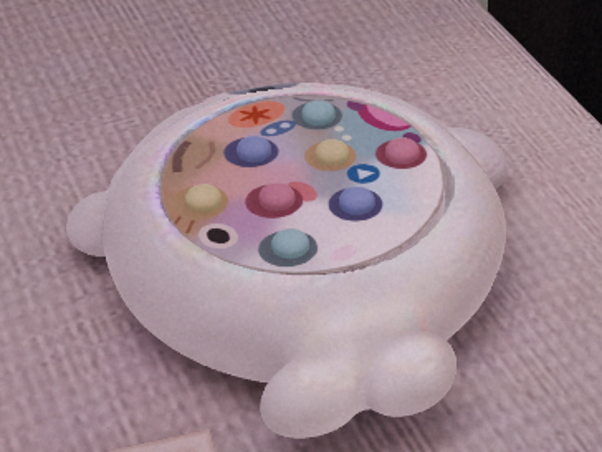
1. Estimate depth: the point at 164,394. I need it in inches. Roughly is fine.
24 inches
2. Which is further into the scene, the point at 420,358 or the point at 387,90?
The point at 387,90
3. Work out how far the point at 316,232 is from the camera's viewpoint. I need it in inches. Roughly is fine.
24 inches
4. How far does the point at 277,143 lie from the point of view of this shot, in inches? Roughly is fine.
26 inches
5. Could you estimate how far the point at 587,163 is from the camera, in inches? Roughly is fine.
29 inches
